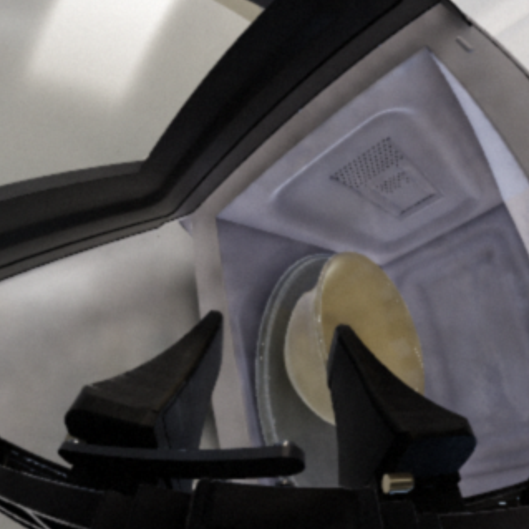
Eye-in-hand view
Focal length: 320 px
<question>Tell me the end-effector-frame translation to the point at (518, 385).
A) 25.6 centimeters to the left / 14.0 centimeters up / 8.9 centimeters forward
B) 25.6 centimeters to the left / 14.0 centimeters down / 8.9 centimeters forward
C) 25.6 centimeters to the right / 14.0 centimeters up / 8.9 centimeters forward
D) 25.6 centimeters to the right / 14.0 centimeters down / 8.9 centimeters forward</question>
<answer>D)</answer>
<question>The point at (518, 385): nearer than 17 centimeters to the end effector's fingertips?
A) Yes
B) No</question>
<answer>B)</answer>
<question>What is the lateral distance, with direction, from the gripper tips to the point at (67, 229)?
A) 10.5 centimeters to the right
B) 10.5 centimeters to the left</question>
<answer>B)</answer>
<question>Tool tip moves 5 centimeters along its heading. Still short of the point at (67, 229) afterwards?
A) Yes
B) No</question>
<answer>B)</answer>
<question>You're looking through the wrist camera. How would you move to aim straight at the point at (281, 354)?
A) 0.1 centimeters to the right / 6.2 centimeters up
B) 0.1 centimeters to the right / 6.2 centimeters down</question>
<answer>B)</answer>
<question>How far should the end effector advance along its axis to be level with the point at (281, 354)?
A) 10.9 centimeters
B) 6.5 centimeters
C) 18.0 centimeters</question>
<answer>B)</answer>
